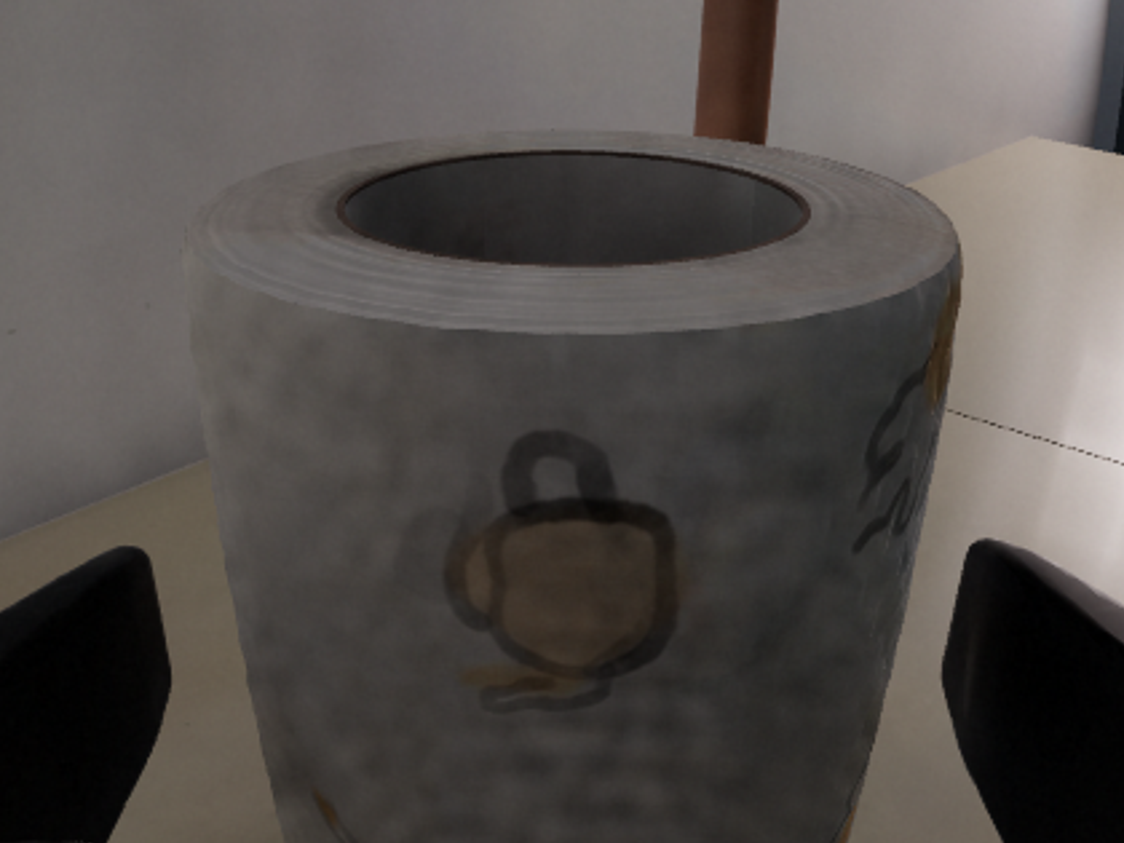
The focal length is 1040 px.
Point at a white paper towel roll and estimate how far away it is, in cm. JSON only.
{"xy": [686, 440], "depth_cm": 7.4}
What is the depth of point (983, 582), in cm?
11.0
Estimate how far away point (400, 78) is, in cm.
59.4
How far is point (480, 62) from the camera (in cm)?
64.1
